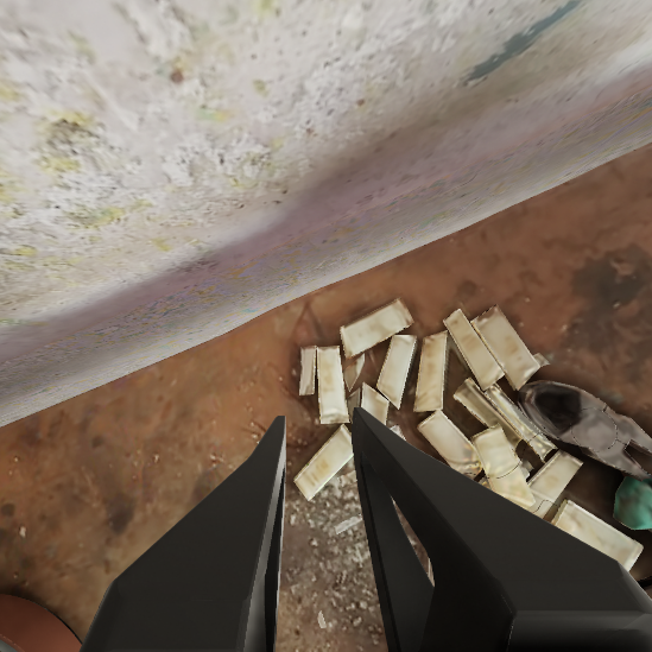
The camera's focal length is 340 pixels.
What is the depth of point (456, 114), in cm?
20.0
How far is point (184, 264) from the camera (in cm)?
26.1
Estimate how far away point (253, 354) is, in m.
0.197
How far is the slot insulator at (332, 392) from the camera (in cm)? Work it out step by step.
Actual size ≈ 4.0 cm
Edge pixels: (331, 346), (334, 422)
Size in pixels = √((334 − 331)² + (422 − 346)²) = 76 px
Depth = focal length × actual size / size in pixels = 340 × 4.0 / 76 = 17.9 cm
